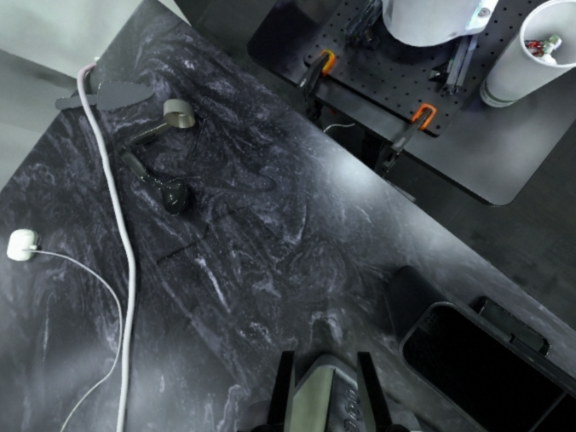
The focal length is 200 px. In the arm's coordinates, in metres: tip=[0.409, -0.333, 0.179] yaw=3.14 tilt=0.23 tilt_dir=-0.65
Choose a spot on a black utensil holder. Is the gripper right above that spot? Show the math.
Black utensil holder: at (433, 337)
Spot straight below the gripper: (341, 280)
Error right in the image ~ 0.109 m
Error up in the image ~ -0.058 m
Image right, in the arm's axes = (cos(yaw), sin(yaw)) = (cos(3.14), sin(3.14)) = (-1.000, 0.002)
Image up, in the arm's axes = (-sin(yaw), cos(yaw)) = (-0.002, -1.000)
Move = error right * image right + error up * image up = 0.109 * (-1.000, 0.002) + (-0.058) * (-0.002, -1.000) = (-0.109, 0.058) m
New position = tip + move = (0.409, -0.333) + (-0.109, 0.058) = (0.300, -0.275) m
Distance to move = sqrt((-0.109)**2 + 0.058**2) = 0.123 m
Lined up (within 0.02 m)? 0.123 >= 0.02, so no
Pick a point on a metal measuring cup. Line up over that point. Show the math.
Metal measuring cup: at (179, 118)
Spot straight below the gripper: (341, 280)
Error right in the image ~ -0.276 m
Error up in the image ~ 0.259 m
Image right, in the arm's axes = (cos(yaw), sin(yaw)) = (cos(3.14), sin(3.14)) = (-1.000, 0.002)
Image up, in the arm's axes = (-sin(yaw), cos(yaw)) = (-0.002, -1.000)
Move = error right * image right + error up * image up = -0.276 * (-1.000, 0.002) + 0.259 * (-0.002, -1.000) = (0.275, -0.260) m
New position = tip + move = (0.409, -0.333) + (0.275, -0.260) = (0.684, -0.593) m
Distance to move = sqrt(0.275**2 + (-0.260)**2) = 0.378 m
Lined up to begin with (within 0.02 m)? 0.378 >= 0.02, so no
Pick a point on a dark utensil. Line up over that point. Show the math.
Dark utensil: at (177, 195)
Spot straight below the gripper: (341, 280)
Error right in the image ~ -0.275 m
Error up in the image ~ 0.126 m
Image right, in the arm's axes = (cos(yaw), sin(yaw)) = (cos(3.14), sin(3.14)) = (-1.000, 0.002)
Image up, in the arm's axes = (-sin(yaw), cos(yaw)) = (-0.002, -1.000)
Move = error right * image right + error up * image up = -0.275 * (-1.000, 0.002) + 0.126 * (-0.002, -1.000) = (0.275, -0.127) m
New position = tip + move = (0.409, -0.333) + (0.275, -0.127) = (0.684, -0.460) m
Distance to move = sqrt(0.275**2 + (-0.127)**2) = 0.303 m
Lined up to begin with (within 0.02 m)? 0.303 >= 0.02, so no
